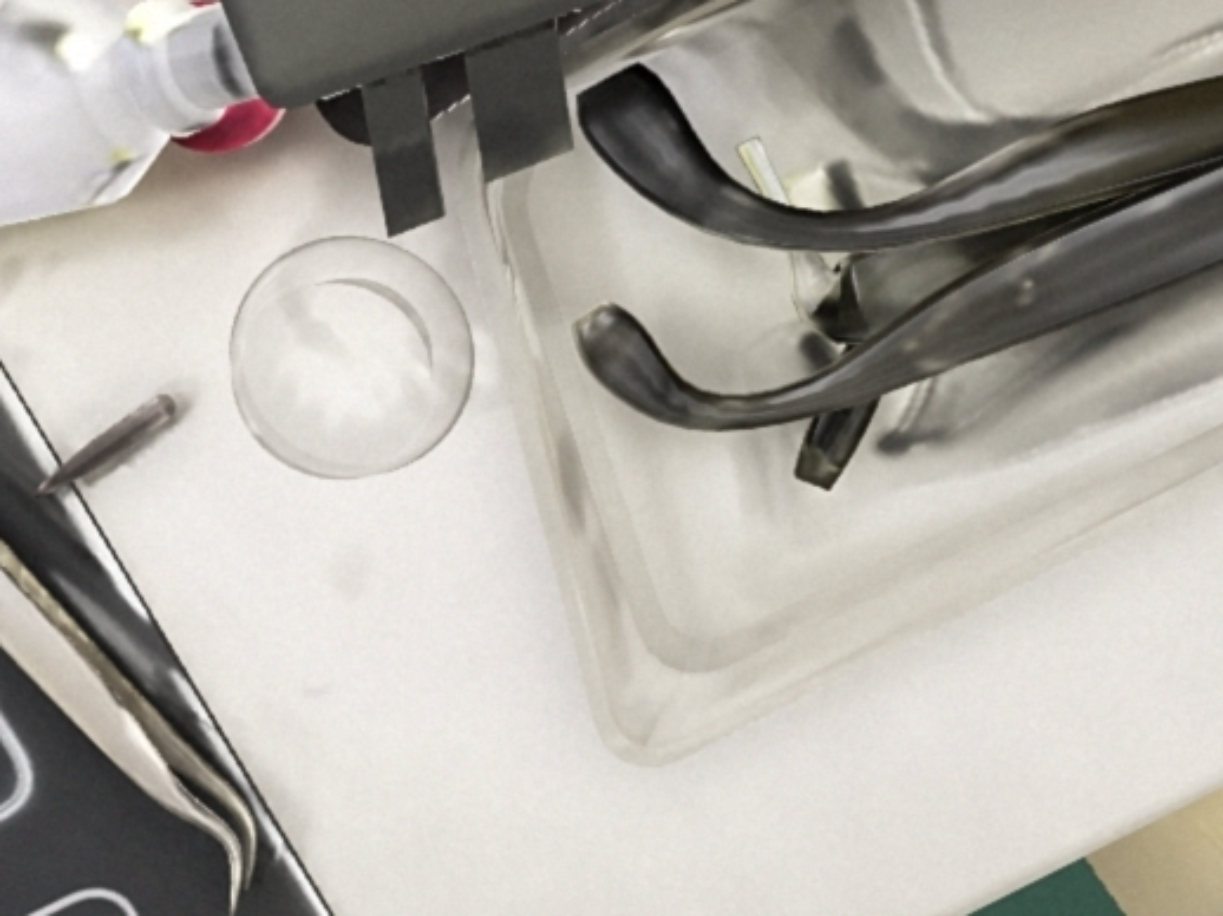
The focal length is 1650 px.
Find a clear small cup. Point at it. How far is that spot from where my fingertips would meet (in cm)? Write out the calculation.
Where the fingertips would meet: at (514, 359), depth ≈ 6.7 cm
Clear small cup: at (378, 381), depth ≈ 25.6 cm
Forward = object depth - fingertip depth = 25.6 - 6.7 = 18.9 cm
Right of the fingertips ≈ -2.8 cm
Down from the fingertips ≈ 0.3 cm
Total distance = √(forward² + right² + down²) = √(18.9² + (-2.8)² + 0.3²) = 19.1 cm
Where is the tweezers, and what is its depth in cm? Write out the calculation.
Location: (81, 671)
Edge pixels: (1, 646), (55, 599)
Span in pixels = √((55 - 1)² + (646 - 599)²) = 72 px
Real span ≈ 1.1 cm
Distance = focal length · real span / span in pixels = 1650 · 1.1 / 72 = 25.2 cm
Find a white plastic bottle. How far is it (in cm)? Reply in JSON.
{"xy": [41, 135], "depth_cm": 20.4}
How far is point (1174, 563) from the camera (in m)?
0.262
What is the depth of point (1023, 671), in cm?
26.7
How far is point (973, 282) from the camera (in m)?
0.240
